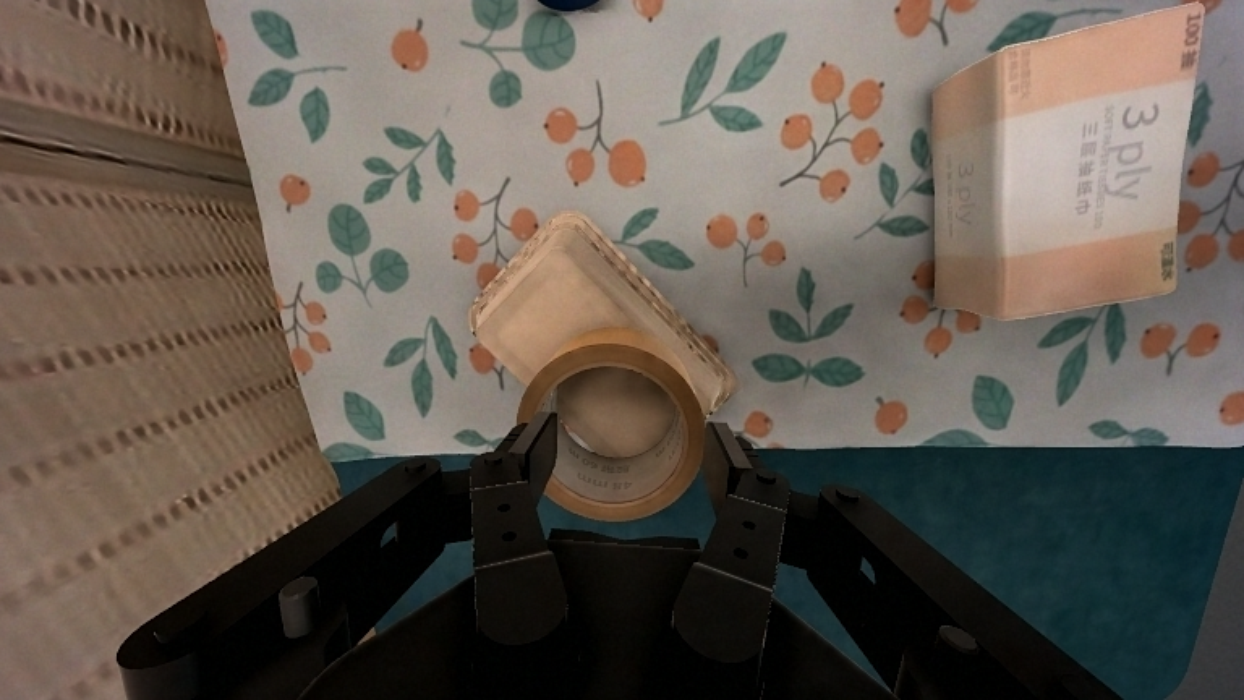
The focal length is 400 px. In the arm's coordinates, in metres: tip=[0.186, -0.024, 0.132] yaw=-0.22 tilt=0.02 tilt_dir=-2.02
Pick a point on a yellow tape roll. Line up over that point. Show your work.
Yellow tape roll: pixel (643, 485)
Going straight down, the gripper lands at: (634, 368)
Error right in the image ~ 0.009 m
Error up in the image ~ -0.055 m
Image right, in the arm's axes = (cos(yaw), sin(yaw)) = (cos(-0.22), sin(-0.22)) = (0.976, -0.218)
Image up, in the arm's axes = (-sin(yaw), cos(yaw)) = (0.218, 0.976)
Move = error right * image right + error up * image up = 0.009 * (0.976, -0.218) + (-0.055) * (0.218, 0.976) = (-0.003, -0.056) m
New position = tip + move = (0.186, -0.024) + (-0.003, -0.056) = (0.183, -0.080) m
Distance to move = sqrt((-0.003)**2 + (-0.056)**2) = 0.056 m
Already lined up (within 0.02 m)? 0.056 >= 0.02, so no
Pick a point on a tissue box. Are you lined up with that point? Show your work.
Tissue box: pixel (1050, 140)
Going straight down, the gripper lands at: (634, 368)
Error right in the image ~ 0.205 m
Error up in the image ~ 0.137 m
Image right, in the arm's axes = (cos(yaw), sin(yaw)) = (cos(-0.22), sin(-0.22)) = (0.976, -0.218)
Image up, in the arm's axes = (-sin(yaw), cos(yaw)) = (0.218, 0.976)
Move = error right * image right + error up * image up = 0.205 * (0.976, -0.218) + 0.137 * (0.218, 0.976) = (0.230, 0.089) m
New position = tip + move = (0.186, -0.024) + (0.230, 0.089) = (0.416, 0.065) m
Distance to move = sqrt(0.230**2 + 0.089**2) = 0.247 m
Lined up (within 0.02 m)? 0.247 >= 0.02, so no
